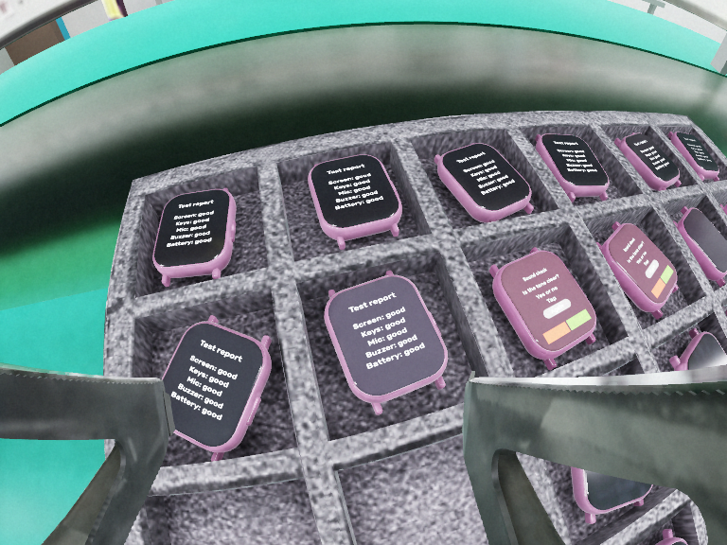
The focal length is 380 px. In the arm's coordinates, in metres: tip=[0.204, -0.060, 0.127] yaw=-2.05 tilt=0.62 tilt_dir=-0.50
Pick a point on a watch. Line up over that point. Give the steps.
Watch: at (230, 384)
Where the gripper would land: (331, 439)
Gap right in the image ≈ -0.034 m
Gap up in the image ≈ 0.016 m
Image right, in the arm's axes = (cos(yaw), sin(yaw)) = (cos(-2.05), sin(-2.05)) = (-0.461, -0.887)
Image up, in the arm's axes = (-sin(yaw), cos(yaw)) = (0.887, -0.461)
Move = gap right × image right + gap up × image up = -0.034 × (-0.461, -0.887) + 0.016 × (0.887, -0.461) = (0.030, 0.023) m
New position = tip + move = (0.204, -0.060) + (0.030, 0.023) = (0.234, -0.037) m
Distance to move = √(0.030² + 0.023²) = 0.038 m
Already lined up (within 0.02 m)? 0.038 ≥ 0.02, so no
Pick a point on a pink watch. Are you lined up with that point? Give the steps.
Pink watch: at (630, 262)
Where the gripper would land: (331, 439)
Gap right in the image ≈ 0.143 m
Gap up in the image ≈ 0.068 m
Image right, in the arm's axes = (cos(yaw), sin(yaw)) = (cos(-2.05), sin(-2.05)) = (-0.461, -0.887)
Image up, in the arm's axes = (-sin(yaw), cos(yaw)) = (0.887, -0.461)
Move = gap right × image right + gap up × image up = 0.143 × (-0.461, -0.887) + 0.068 × (0.887, -0.461) = (-0.006, -0.158) m
New position = tip + move = (0.204, -0.060) + (-0.006, -0.158) = (0.198, -0.218) m
Distance to move = √((-0.006)² + (-0.158)²) = 0.158 m
Lined up (within 0.02 m)? 0.158 ≥ 0.02, so no
